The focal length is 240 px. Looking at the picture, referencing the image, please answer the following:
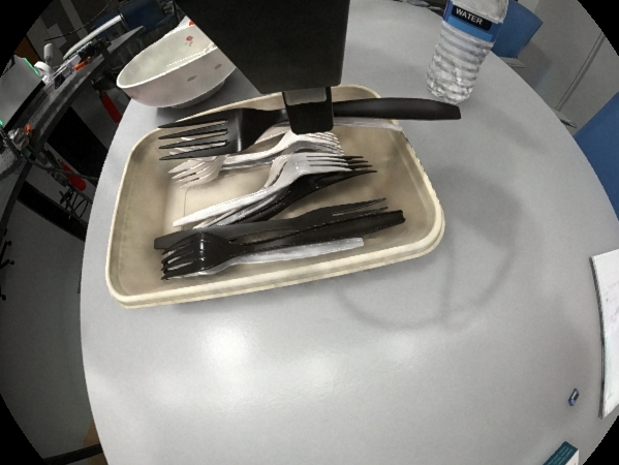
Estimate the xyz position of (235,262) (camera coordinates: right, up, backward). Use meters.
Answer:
(-0.052, -0.021, -0.164)

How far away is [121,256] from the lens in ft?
0.44

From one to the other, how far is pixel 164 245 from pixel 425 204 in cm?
18.5

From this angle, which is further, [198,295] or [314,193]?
[314,193]

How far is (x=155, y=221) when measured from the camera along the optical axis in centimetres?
17.3

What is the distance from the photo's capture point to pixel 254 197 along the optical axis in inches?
7.03

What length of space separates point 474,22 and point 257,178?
26.5 centimetres

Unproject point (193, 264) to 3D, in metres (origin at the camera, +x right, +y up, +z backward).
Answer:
(-0.075, -0.020, -0.145)

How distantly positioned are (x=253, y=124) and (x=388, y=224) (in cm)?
10.3

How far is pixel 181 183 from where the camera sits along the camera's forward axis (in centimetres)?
20.2

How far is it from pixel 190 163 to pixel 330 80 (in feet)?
0.51

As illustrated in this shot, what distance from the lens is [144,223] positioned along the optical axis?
0.16 metres

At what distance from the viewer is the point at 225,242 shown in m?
0.15

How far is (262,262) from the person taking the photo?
167 mm

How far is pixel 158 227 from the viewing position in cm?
17.4

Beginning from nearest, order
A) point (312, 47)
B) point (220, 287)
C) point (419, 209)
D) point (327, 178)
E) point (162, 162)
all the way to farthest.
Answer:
1. point (312, 47)
2. point (220, 287)
3. point (419, 209)
4. point (327, 178)
5. point (162, 162)

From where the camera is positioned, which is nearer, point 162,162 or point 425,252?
point 425,252
